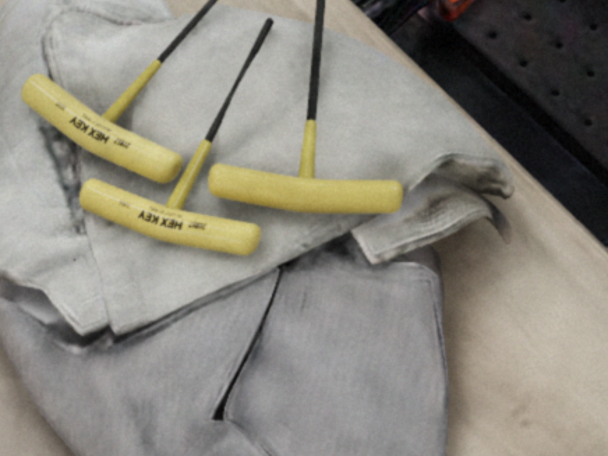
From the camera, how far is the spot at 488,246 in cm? about 82.6 centimeters
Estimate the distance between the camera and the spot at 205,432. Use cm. about 73.5 centimeters
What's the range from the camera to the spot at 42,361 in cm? about 75.7 centimeters
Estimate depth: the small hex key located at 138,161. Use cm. about 78.9 centimeters
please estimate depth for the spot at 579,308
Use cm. about 80.7 centimeters
